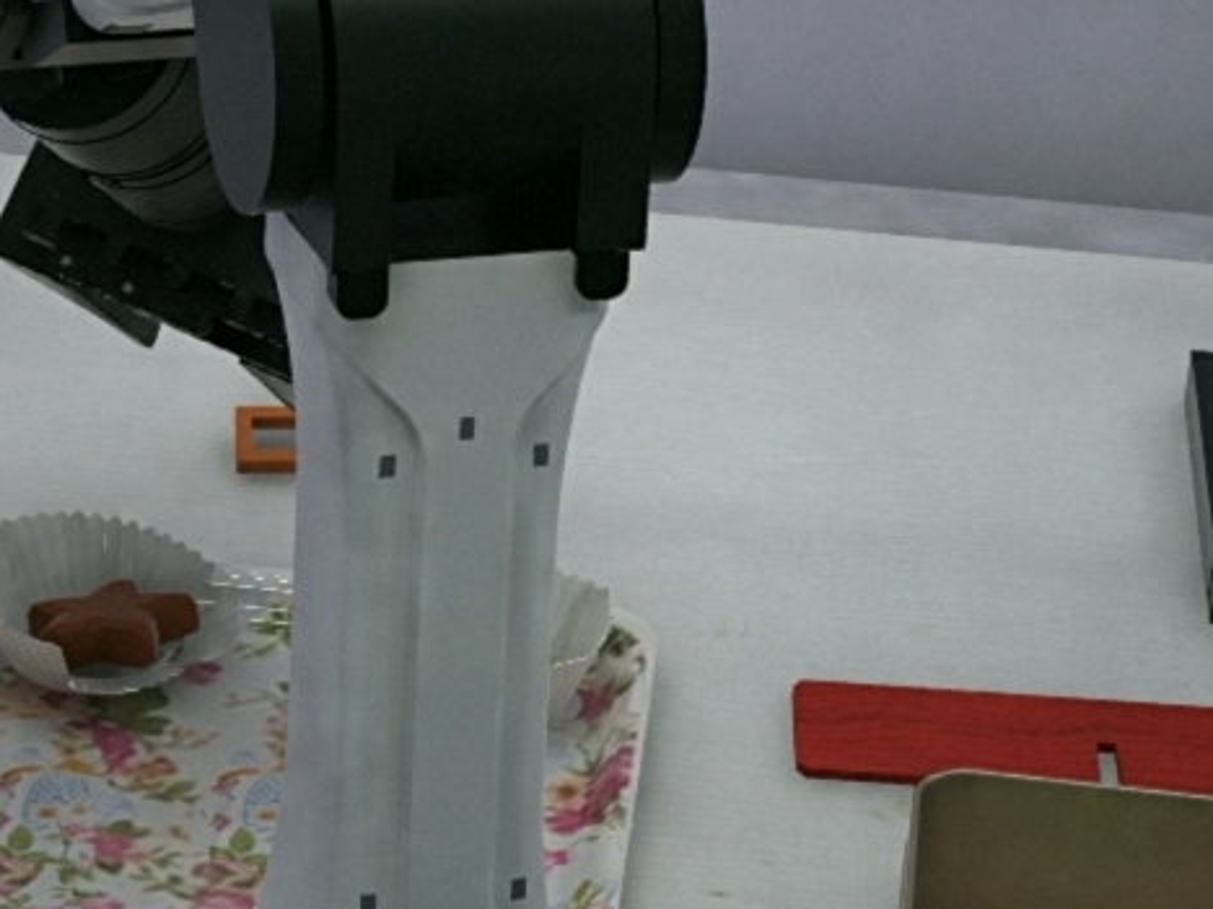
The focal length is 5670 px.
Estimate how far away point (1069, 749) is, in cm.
163.8
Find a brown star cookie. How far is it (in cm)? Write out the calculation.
Location: (115, 612)
Endpoints: (28, 626), (199, 620)
Apparent span = √((199 − 28)² + (626 − 620)²) = 171 px
True span ≈ 5.0 cm
Depth = focal length × true span / apparent span = 5670 × 5.0 / 171 = 165.8 cm
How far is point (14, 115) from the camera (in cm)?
142.8
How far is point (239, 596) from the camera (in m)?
1.67
